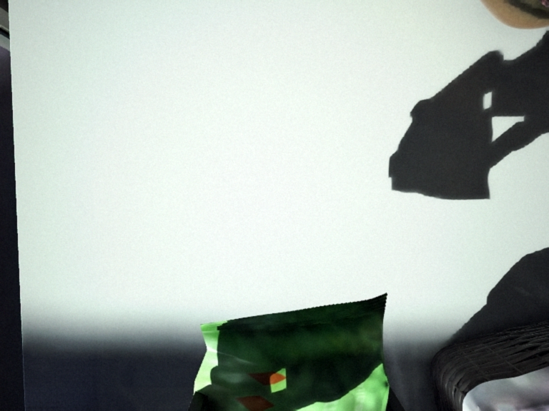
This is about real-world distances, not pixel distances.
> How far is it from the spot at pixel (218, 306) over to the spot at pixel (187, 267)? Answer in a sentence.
The distance is about 5.2 cm.
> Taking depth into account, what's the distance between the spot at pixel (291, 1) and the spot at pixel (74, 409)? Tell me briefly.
Close to 48.0 cm.
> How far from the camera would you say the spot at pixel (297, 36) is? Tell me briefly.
23.2 cm or so.
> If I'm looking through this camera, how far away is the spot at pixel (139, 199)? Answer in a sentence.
That's 23.9 cm.
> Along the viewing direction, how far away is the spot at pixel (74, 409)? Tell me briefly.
Depth: 24.8 cm.
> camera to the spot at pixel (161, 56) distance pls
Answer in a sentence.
That's 23.4 cm.
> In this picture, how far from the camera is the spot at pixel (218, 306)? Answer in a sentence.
I'd estimate 24.3 cm.
